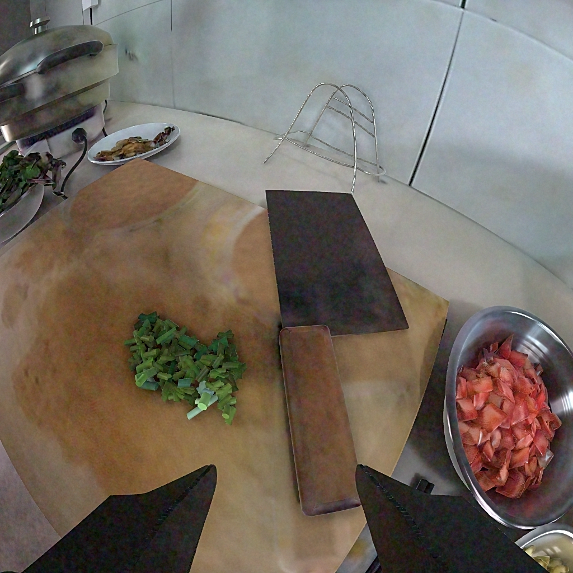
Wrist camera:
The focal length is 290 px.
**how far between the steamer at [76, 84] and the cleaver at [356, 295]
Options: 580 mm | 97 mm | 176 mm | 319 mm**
580 mm

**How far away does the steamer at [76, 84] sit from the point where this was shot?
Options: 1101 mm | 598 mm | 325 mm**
325 mm

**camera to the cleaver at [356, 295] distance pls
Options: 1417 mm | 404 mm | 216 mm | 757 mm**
216 mm

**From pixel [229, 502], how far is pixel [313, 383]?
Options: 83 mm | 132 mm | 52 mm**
83 mm

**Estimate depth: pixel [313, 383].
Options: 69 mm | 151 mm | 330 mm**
151 mm

